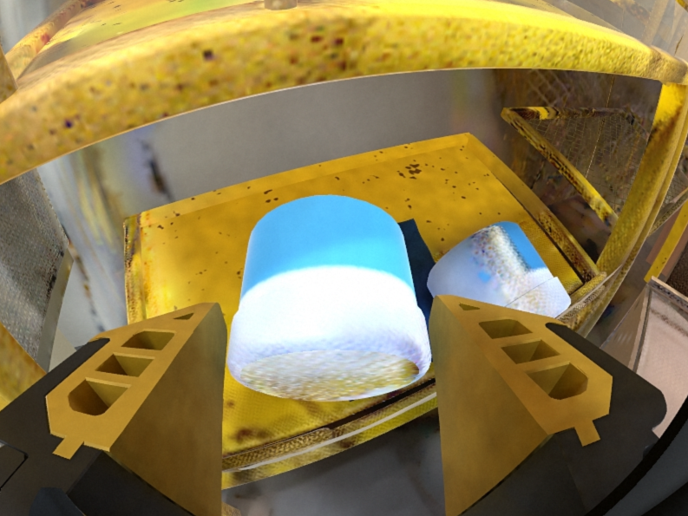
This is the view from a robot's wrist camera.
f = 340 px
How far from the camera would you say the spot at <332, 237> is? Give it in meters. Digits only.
0.090
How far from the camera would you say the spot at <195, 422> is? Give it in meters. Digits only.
0.066
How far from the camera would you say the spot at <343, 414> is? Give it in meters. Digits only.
0.155
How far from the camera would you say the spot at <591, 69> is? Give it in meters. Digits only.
0.064
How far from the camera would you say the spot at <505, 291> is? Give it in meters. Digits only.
0.127
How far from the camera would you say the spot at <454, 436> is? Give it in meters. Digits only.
0.074
